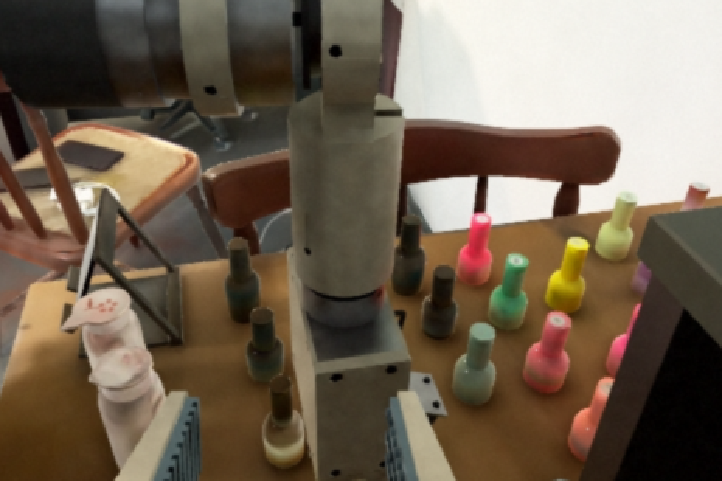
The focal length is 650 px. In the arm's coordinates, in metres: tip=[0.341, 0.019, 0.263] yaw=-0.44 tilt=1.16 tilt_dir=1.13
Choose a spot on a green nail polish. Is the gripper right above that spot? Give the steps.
Green nail polish: pixel (514, 312)
Spot straight below the gripper: below the image
Error right in the image ~ 0.168 m
Error up in the image ~ 0.293 m
Image right, in the arm's axes = (cos(yaw), sin(yaw)) = (cos(-0.44), sin(-0.44)) = (0.905, -0.426)
Image up, in the arm's axes = (-sin(yaw), cos(yaw)) = (0.426, 0.905)
Move = error right * image right + error up * image up = 0.168 * (0.905, -0.426) + 0.293 * (0.426, 0.905) = (0.277, 0.194) m
Goal = tip + move = (0.341, 0.019) + (0.277, 0.194) = (0.618, 0.213) m
Distance to move = sqrt(0.277**2 + 0.194**2) = 0.338 m
Lined up (within 0.02 m)? 0.338 >= 0.02, so no
